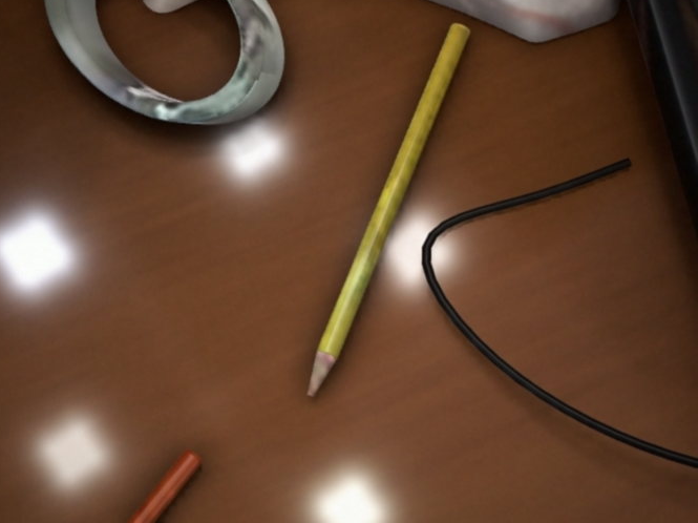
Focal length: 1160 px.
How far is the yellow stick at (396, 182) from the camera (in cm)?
43.4
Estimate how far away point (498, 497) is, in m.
0.383
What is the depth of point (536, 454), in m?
0.387
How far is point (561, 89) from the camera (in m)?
0.432
